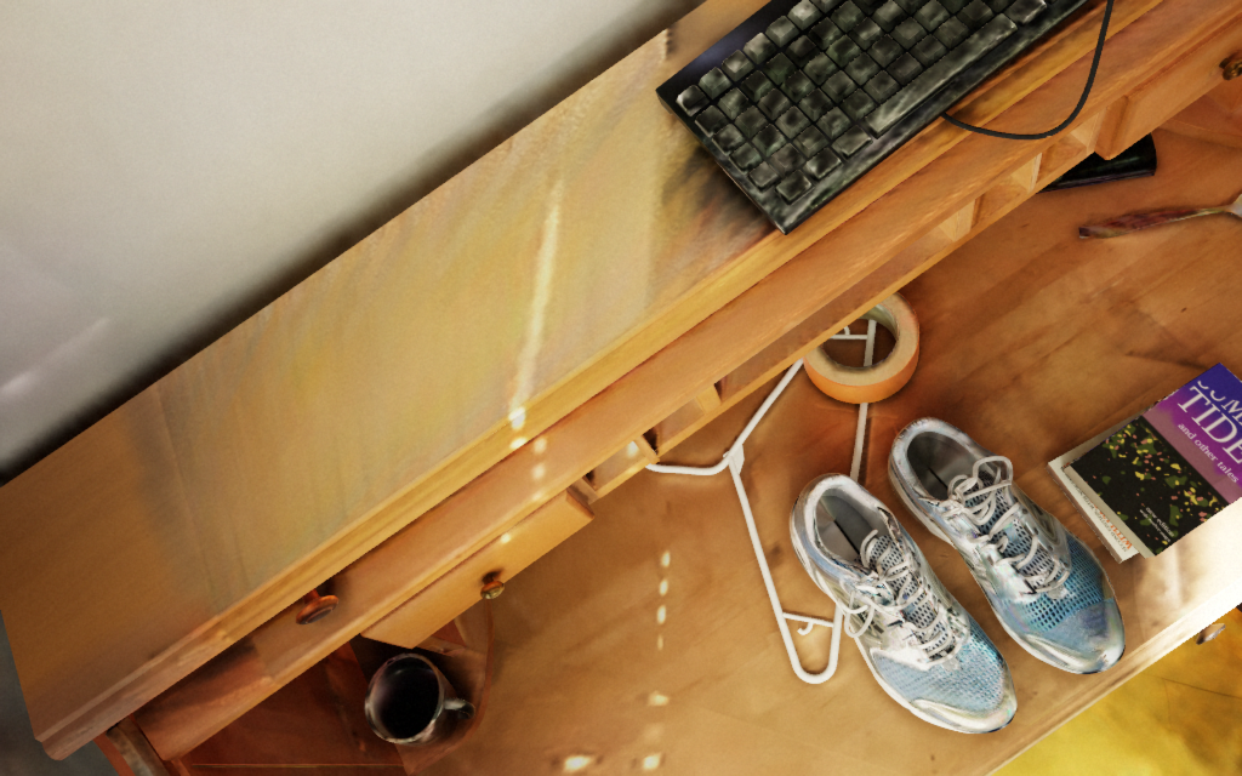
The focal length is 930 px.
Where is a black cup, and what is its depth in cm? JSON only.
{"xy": [403, 706], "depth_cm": 94.7}
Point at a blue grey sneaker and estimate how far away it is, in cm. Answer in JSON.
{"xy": [1065, 629], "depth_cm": 78.2}
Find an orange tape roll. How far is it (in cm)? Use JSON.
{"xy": [830, 376], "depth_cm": 92.8}
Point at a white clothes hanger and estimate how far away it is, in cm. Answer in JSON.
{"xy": [731, 457], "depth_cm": 97.2}
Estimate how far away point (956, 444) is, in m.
0.894
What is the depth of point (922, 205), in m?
0.623
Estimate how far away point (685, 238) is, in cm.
60.1
